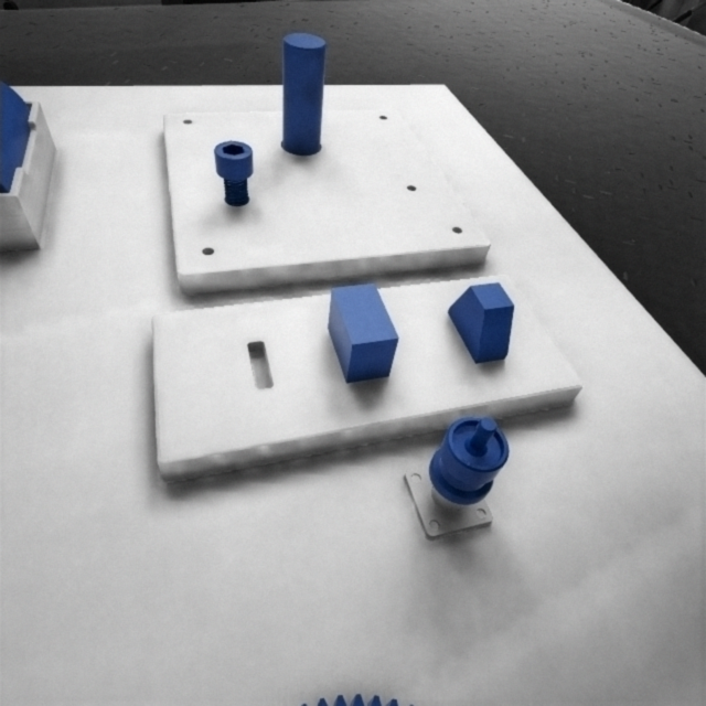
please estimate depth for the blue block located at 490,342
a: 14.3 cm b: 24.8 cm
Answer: a
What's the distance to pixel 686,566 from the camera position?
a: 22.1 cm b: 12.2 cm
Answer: b
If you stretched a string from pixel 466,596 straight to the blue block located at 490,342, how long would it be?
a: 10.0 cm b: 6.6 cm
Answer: b
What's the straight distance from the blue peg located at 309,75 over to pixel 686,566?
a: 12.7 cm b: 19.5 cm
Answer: b
